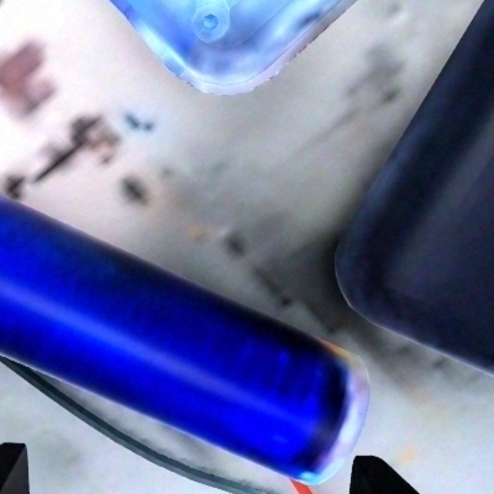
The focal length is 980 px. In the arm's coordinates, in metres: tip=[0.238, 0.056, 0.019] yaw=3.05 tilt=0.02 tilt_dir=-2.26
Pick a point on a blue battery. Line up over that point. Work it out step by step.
Blue battery: pixel (47, 271)
Spot straight below the gripper: (188, 356)
Gap right in the image ≈ -0.020 m
Gap up in the image ≈ 0.012 m
Image right, in the arm's axes = (cos(yaw), sin(yaw)) = (cos(3.05), sin(3.05)) = (-0.996, 0.091)
Image up, in the arm's axes = (-sin(yaw), cos(yaw)) = (-0.091, -0.996)
Move = gap right * image right + gap up * image up = -0.020 * (-0.996, 0.091) + 0.012 * (-0.091, -0.996) = (0.019, -0.014) m
New position = tip + move = (0.238, 0.056) + (0.019, -0.014) = (0.257, 0.042) m
Distance to move = sqrt(0.019^2 + (-0.014)^2) = 0.024 m
Lined up already (within 0.02 m)? 0.024 >= 0.02, so no
